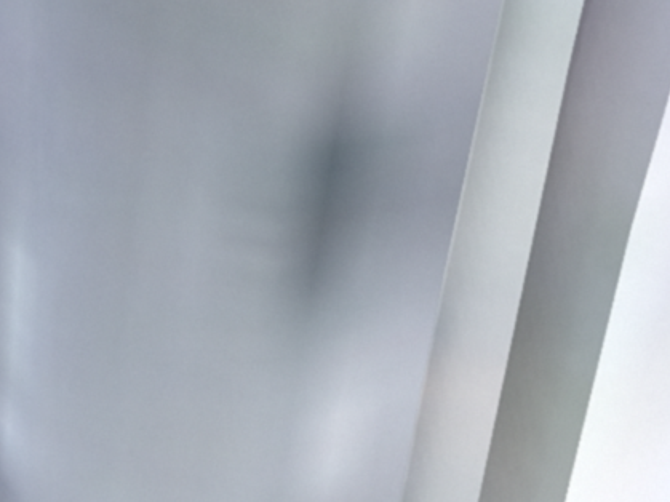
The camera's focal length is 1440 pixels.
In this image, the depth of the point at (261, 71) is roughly 41 mm.
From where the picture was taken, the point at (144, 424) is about 46 mm away.
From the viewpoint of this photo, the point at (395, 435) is 51 mm away.
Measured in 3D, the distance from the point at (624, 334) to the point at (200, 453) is 16 mm.
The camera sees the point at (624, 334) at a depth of 52 mm.
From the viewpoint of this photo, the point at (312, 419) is 48 mm away.
